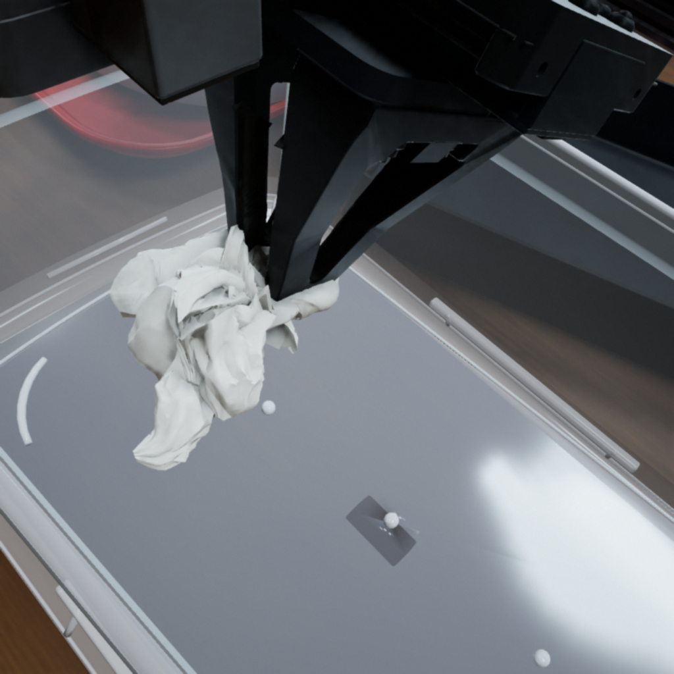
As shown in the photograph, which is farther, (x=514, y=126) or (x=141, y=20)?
(x=514, y=126)

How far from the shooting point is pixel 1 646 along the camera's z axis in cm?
18.8

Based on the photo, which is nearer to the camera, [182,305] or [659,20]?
[182,305]

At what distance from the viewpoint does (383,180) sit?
0.565ft

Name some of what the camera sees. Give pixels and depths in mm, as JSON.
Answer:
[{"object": "white crumpled napkin", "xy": [218, 314], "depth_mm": 164}]

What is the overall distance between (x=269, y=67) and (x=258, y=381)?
0.076 meters

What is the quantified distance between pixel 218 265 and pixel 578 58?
101mm

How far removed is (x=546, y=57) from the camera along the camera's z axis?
0.100 meters

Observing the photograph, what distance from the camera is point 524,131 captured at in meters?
0.113

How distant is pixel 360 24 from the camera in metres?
0.156

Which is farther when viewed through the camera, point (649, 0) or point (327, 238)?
point (649, 0)

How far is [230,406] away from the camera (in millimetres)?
169

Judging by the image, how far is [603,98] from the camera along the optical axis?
0.407 feet

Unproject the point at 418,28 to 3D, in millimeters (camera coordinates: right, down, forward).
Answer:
(18, -67, 139)

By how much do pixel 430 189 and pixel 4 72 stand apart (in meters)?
0.107

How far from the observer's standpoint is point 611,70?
118 mm

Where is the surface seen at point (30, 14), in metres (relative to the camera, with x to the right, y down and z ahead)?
(-0.039, -0.041, 0.082)

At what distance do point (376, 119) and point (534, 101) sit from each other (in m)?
0.028
